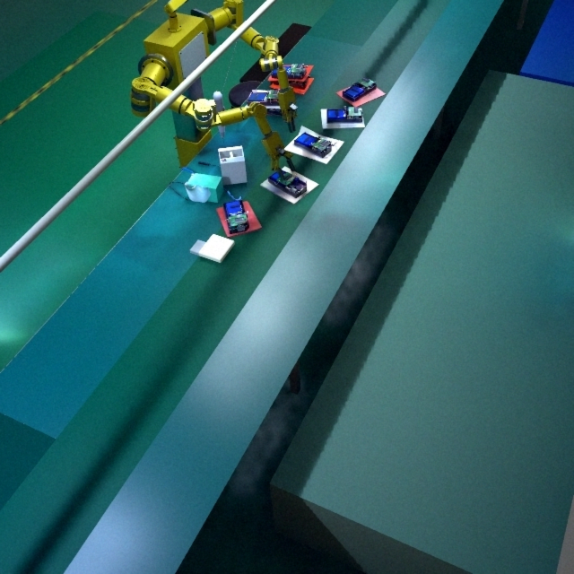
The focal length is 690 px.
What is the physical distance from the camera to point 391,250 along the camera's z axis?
13.991 ft

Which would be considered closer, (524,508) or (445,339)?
(524,508)

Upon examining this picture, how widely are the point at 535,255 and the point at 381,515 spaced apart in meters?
1.650

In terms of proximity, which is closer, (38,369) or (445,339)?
(38,369)

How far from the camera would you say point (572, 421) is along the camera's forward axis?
288.6 centimetres

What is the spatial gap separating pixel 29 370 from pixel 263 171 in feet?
5.074

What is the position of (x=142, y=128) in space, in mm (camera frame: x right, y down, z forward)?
(-530, -579, 2508)

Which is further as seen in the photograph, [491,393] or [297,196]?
[297,196]

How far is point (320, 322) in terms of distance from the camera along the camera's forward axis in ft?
12.815

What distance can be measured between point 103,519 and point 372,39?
11.195 feet

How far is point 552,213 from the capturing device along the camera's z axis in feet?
12.253

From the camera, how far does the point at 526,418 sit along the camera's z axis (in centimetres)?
290.5

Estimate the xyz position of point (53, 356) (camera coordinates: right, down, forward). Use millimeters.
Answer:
(-968, 288, 2841)

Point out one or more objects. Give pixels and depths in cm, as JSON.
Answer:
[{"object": "green conveyor belt", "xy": [196, 308], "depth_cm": 298.7}, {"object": "teal box", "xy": [203, 193], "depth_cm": 339.7}, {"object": "white boxy machine", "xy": [232, 164], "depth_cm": 343.5}]

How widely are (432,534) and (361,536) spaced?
0.286 metres

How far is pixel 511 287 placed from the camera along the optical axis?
3.394 meters

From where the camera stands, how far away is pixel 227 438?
2558 mm

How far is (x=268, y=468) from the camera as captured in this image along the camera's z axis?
3317 mm
